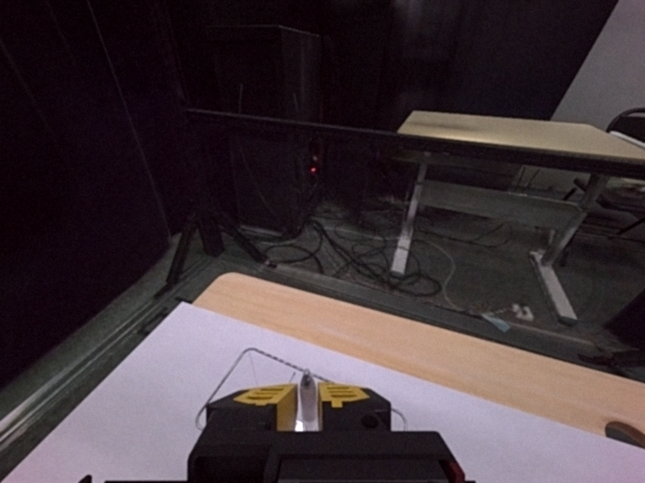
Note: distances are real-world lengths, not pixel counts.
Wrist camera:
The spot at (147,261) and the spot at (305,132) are 1.07 meters apart.
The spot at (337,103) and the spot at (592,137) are 1.30 meters apart.
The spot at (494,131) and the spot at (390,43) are 0.97 meters apart.
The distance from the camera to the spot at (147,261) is 1.35 meters.
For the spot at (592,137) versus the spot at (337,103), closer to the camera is the spot at (592,137).
